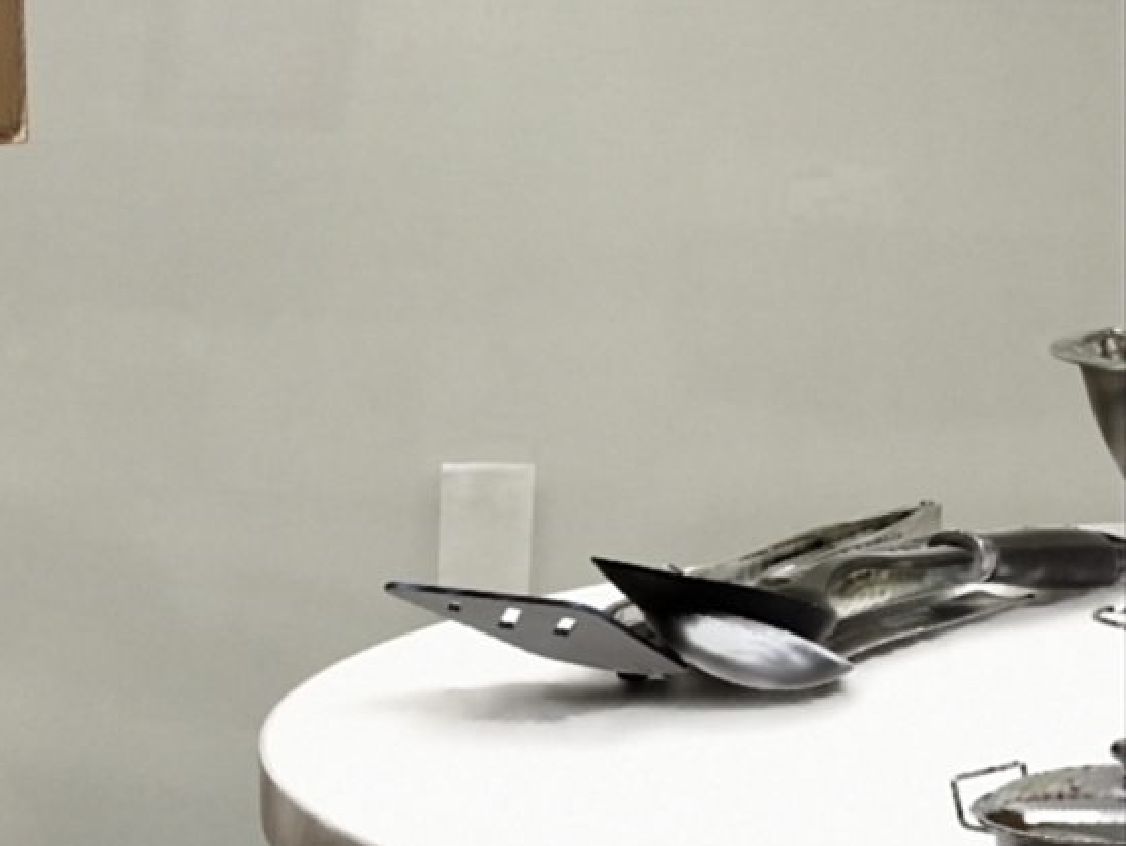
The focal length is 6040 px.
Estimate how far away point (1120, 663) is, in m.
2.12
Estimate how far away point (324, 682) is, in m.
2.13
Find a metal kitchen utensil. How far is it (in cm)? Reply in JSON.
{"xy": [692, 629], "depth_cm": 204.1}
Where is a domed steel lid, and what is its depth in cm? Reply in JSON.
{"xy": [1078, 792], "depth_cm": 164.9}
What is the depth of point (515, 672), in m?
2.13
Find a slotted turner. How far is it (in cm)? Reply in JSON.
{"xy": [633, 657], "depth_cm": 207.5}
